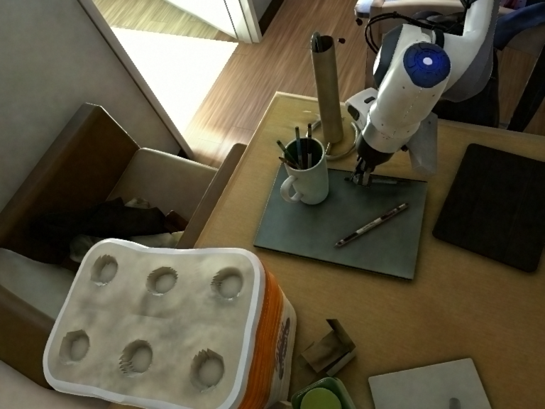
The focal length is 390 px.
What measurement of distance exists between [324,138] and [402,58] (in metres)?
0.418

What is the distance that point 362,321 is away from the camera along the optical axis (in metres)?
0.758

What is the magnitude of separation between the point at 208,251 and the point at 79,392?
0.820 ft

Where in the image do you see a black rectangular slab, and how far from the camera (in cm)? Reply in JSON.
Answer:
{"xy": [482, 204], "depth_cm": 80.2}

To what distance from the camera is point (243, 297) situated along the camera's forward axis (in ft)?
1.716

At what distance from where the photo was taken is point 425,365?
69.9cm

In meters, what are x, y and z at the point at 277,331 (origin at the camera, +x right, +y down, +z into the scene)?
(0.009, 0.209, 0.634)

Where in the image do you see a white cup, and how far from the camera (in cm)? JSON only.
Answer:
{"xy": [312, 180], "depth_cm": 78.1}

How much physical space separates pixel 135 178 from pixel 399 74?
1.167 metres

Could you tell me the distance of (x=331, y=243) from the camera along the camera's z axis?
828 millimetres

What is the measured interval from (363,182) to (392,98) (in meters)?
0.214

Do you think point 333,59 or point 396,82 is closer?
point 396,82

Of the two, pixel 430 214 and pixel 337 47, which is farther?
pixel 337 47

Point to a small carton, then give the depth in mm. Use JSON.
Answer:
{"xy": [333, 357], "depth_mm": 631}

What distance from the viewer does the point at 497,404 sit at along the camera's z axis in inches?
25.52

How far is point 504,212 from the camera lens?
0.784 m

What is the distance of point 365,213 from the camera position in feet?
2.767

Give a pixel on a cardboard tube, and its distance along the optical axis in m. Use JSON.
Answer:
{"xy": [328, 82], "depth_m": 0.787}

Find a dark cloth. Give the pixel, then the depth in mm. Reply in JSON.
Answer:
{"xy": [45, 231], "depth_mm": 1248}

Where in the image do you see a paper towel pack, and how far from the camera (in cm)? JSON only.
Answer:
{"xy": [221, 315], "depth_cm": 51.8}

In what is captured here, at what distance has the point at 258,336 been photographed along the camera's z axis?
1.703 ft

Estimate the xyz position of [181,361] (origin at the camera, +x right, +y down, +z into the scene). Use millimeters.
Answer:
(-118, 203, 500)

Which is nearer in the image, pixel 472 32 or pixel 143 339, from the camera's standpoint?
pixel 143 339
